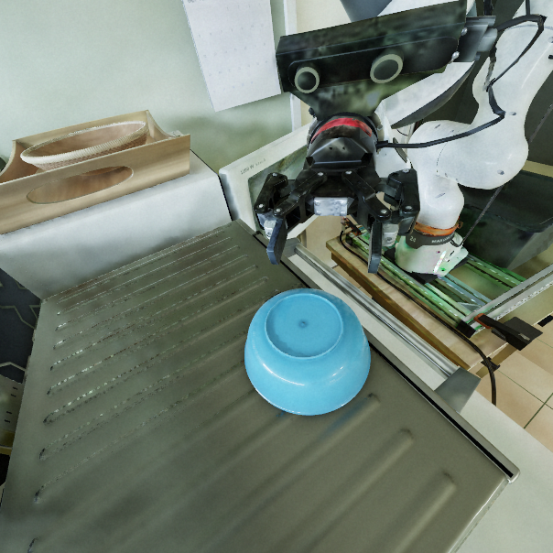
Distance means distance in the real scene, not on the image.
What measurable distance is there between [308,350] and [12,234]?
19.39 inches

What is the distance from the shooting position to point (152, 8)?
0.693m

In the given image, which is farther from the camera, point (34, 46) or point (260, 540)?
point (34, 46)

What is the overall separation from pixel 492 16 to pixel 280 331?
0.904 ft

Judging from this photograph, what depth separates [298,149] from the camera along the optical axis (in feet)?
1.949

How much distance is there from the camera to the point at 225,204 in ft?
1.558

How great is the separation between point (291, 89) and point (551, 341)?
199.1 cm

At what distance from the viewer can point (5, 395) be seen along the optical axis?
32.0 cm

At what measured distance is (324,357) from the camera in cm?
17.3

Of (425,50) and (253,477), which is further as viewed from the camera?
(425,50)

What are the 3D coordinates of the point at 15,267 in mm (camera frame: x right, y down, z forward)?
(-411, -13, 368)

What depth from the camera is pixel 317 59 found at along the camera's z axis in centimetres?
19.9

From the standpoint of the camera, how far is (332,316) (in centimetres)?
19.7

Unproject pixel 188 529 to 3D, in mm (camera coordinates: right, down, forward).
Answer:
(-55, 158, 145)

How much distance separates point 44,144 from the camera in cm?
53.3

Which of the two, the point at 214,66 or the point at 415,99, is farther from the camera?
the point at 214,66

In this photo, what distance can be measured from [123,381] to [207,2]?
3.564ft
